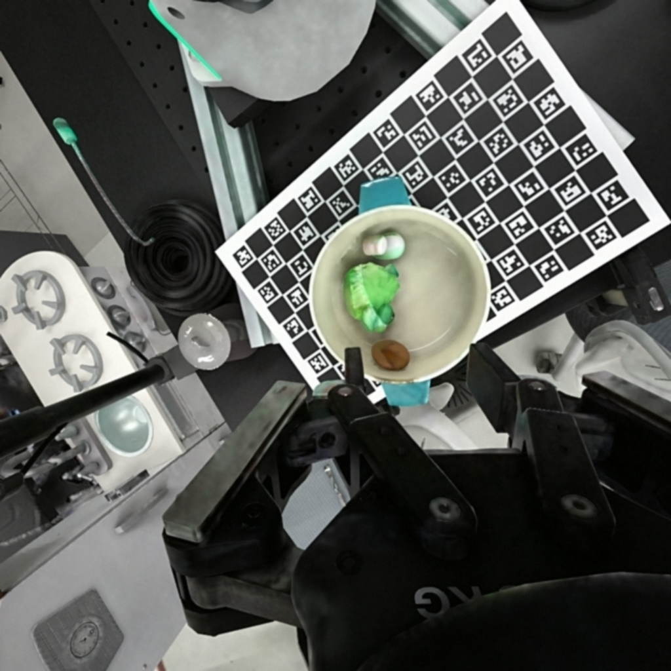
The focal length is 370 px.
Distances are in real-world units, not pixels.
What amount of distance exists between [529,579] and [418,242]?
0.885 feet

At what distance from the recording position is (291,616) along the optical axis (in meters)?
0.073

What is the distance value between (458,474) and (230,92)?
34.9 centimetres

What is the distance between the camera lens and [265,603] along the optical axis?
74mm

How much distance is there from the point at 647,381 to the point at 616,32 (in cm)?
40.1

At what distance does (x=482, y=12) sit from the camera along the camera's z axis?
27.4 centimetres

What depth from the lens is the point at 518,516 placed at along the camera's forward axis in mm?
78

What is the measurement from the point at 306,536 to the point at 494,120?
0.825 m

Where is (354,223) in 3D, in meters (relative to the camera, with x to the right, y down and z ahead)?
(0.013, -0.078, 0.261)

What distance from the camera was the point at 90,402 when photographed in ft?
1.092

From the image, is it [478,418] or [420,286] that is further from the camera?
[478,418]

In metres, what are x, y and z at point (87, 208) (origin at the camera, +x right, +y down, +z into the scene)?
(-0.891, -0.458, 1.344)

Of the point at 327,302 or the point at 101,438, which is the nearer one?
the point at 327,302

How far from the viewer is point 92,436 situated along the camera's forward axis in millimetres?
913

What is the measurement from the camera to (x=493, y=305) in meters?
0.303

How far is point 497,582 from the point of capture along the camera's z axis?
0.065 m

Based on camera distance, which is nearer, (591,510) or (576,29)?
(591,510)
